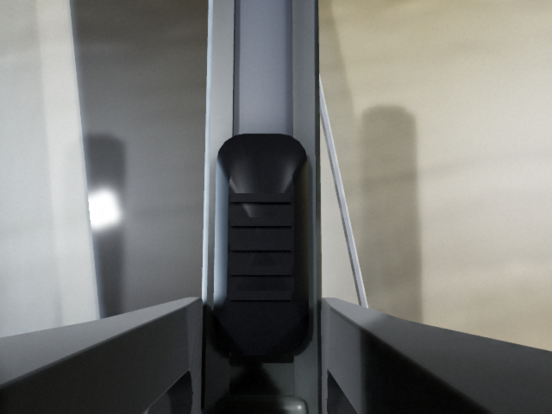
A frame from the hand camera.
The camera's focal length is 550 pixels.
Give the depth of the spot at pixel (341, 337) relative to the camera. (Unit: mm)
=> approximately 68 millimetres
the depth at the spot at pixel (250, 167), in mm?
=> approximately 94 millimetres
For this photo, is the spot at pixel (221, 222) or the spot at pixel (137, 316) closer to the camera?
=> the spot at pixel (137, 316)
How much distance separates the camera from the spot at pixel (315, 167), in mm?
=> approximately 99 millimetres
How far away does the spot at pixel (283, 164) sit from the point where this was shot, in mm?
=> approximately 94 millimetres
Between the spot at pixel (341, 337) and the spot at pixel (221, 222), how far is it, in mm?
=> approximately 34 millimetres
